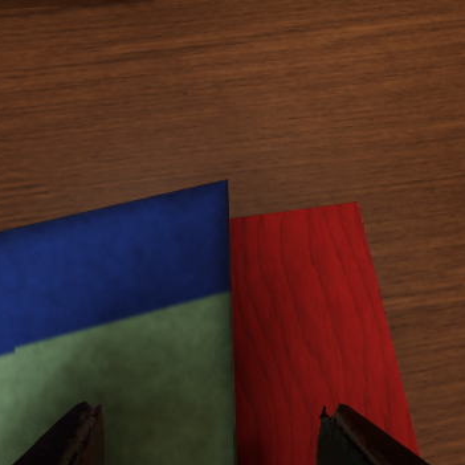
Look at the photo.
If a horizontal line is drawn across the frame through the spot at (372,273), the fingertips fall below it.
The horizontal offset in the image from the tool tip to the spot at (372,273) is 4.5 centimetres to the right.
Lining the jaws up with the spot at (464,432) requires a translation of 10.9 centimetres to the right and 9.5 centimetres down.
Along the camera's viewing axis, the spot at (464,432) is 22.9 centimetres out.
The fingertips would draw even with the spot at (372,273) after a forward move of 5.8 centimetres.
